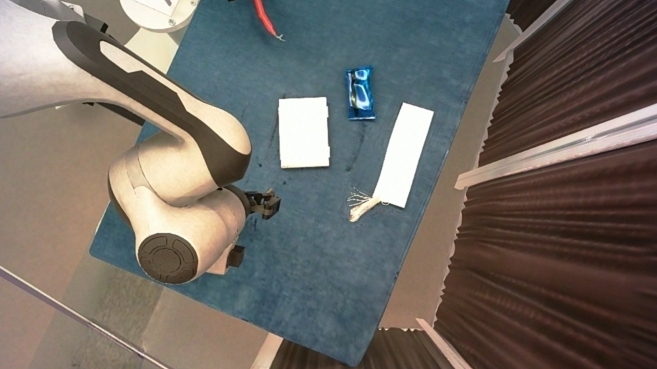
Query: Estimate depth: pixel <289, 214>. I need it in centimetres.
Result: 95 centimeters
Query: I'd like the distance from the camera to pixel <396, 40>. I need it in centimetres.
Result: 98 centimeters
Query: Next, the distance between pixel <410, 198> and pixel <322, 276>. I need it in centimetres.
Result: 24 centimeters
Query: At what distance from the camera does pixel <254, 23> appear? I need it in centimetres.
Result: 98 centimeters
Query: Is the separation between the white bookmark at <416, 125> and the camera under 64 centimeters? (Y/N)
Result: N
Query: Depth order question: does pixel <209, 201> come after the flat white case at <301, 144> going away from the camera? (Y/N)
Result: N
